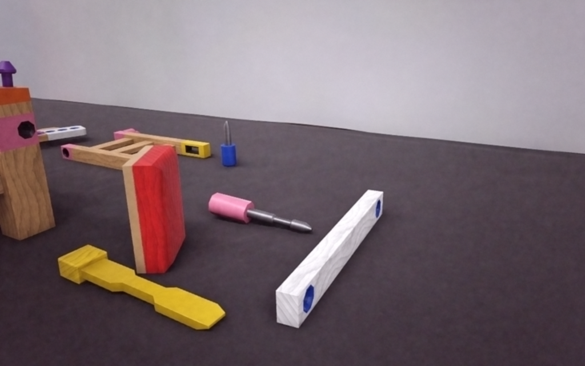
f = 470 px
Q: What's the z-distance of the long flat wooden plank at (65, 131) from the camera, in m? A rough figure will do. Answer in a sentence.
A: The camera sees the long flat wooden plank at (65, 131) at a depth of 0.65 metres.
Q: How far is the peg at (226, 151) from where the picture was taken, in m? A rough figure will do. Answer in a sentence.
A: The camera sees the peg at (226, 151) at a depth of 0.53 metres.
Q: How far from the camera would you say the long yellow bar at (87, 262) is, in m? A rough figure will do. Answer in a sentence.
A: The depth of the long yellow bar at (87, 262) is 0.30 metres.
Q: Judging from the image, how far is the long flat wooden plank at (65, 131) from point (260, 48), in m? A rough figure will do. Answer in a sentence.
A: The distance from the long flat wooden plank at (65, 131) to point (260, 48) is 0.32 metres.
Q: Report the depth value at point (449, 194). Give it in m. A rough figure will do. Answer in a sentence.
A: In this image, the depth of point (449, 194) is roughly 0.44 metres.
